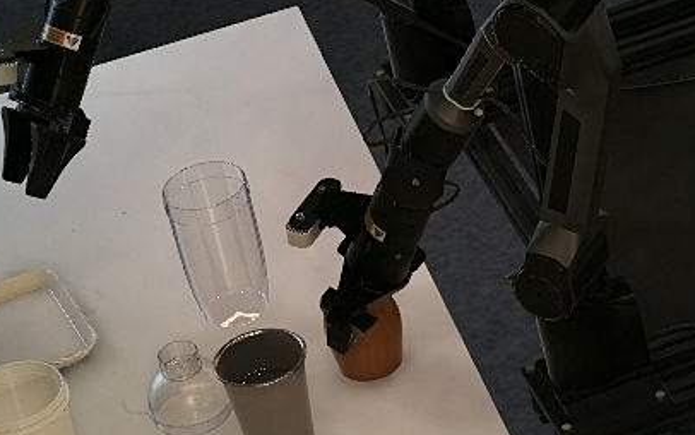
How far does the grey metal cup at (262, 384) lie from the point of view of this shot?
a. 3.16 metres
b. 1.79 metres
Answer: a
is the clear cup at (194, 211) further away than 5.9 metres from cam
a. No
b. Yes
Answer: a
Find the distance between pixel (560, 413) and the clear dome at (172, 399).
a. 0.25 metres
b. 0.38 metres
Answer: b
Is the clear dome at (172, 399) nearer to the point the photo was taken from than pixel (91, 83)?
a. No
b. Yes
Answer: b
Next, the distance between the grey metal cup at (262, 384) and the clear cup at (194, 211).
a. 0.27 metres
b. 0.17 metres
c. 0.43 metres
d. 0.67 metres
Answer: a
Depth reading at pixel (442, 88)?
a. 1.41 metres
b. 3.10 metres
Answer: b
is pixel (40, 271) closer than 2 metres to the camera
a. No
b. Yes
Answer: a
